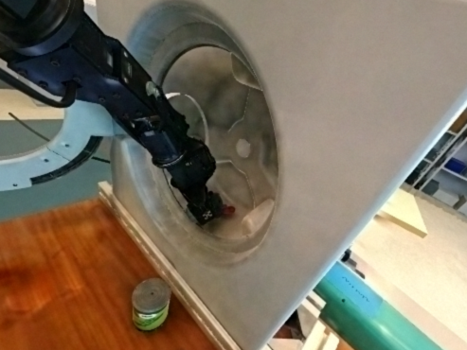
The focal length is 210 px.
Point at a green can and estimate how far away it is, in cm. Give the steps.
Location: (144, 317)
Endpoints: (151, 278), (151, 331)
Apparent size = 331 - 278 = 53 px
True size ~ 6.9 cm
Depth = focal length * true size / apparent size = 210 * 6.9 / 53 = 27.3 cm
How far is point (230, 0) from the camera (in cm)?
13.6
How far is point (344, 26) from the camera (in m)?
0.103
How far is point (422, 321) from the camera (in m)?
0.368
